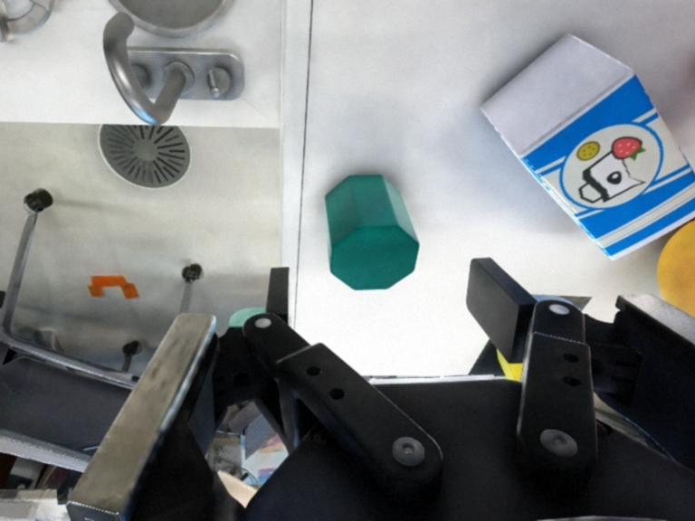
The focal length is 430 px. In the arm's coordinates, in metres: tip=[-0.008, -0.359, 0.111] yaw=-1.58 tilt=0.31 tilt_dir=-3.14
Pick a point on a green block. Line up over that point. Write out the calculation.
Green block: pixel (367, 212)
Spot straight below the gripper: (371, 253)
Offset right in the image ≈ -0.001 m
Offset up in the image ≈ 0.015 m
Image right, in the arm's axes = (cos(yaw), sin(yaw)) = (cos(-1.58), sin(-1.58)) = (-0.009, -1.000)
Image up, in the arm's axes = (-sin(yaw), cos(yaw)) = (1.000, -0.009)
Move = offset right * image right + offset up * image up = -0.001 * (-0.009, -1.000) + 0.015 * (1.000, -0.009) = (0.015, 0.001) m
Target = tip + move = (-0.008, -0.359) + (0.015, 0.001) = (0.007, -0.358) m
Distance to move = sqrt(0.015^2 + 0.001^2) = 0.015 m
Lined up already (within 0.02 m)? 0.015 < 0.02, so yes
